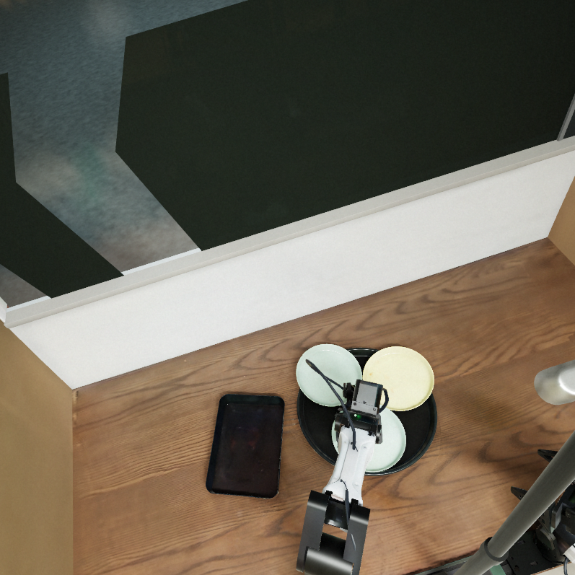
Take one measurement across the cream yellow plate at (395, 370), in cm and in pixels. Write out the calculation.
Real size ~ 17.9 cm
Opposite edges: (378, 351), (422, 403)
Apparent size = sqrt((422 - 378)**2 + (403 - 351)**2) = 68 px
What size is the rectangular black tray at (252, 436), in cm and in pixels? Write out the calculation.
Real size ~ 26.2 cm
Opposite edges: (241, 496), (249, 394)
Apparent size = sqrt((249 - 241)**2 + (496 - 394)**2) = 102 px
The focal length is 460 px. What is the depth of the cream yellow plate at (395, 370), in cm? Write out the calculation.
Depth = focal length * real size / apparent size = 460 * 17.9 / 68 = 121.1 cm
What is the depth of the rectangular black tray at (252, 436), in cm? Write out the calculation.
Depth = focal length * real size / apparent size = 460 * 26.2 / 102 = 118.2 cm
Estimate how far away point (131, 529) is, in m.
1.16
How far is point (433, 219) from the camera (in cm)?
129.4
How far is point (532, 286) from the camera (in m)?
1.40
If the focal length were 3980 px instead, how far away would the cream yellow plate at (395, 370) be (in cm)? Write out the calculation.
Depth = focal length * real size / apparent size = 3980 * 17.9 / 68 = 1047.7 cm
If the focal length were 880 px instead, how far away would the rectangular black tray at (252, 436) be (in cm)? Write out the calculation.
Depth = focal length * real size / apparent size = 880 * 26.2 / 102 = 226.0 cm
